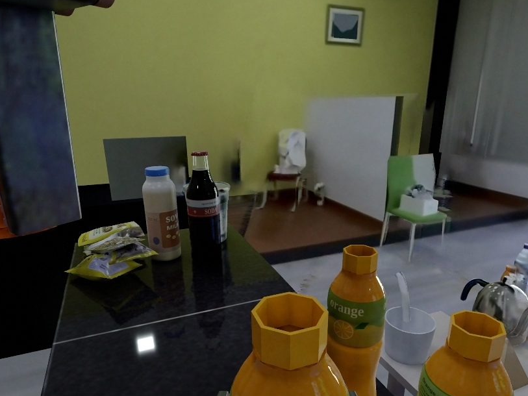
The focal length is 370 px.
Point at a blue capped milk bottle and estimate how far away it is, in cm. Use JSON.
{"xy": [163, 237], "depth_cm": 64.5}
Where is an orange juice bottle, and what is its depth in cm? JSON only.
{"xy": [276, 382], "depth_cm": 12.4}
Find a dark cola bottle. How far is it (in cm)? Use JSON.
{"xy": [202, 250], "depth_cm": 64.4}
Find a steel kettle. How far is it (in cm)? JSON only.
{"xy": [504, 298], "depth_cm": 109.3}
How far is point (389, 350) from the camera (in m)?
1.063
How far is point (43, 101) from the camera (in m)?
0.105
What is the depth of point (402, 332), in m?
1.006
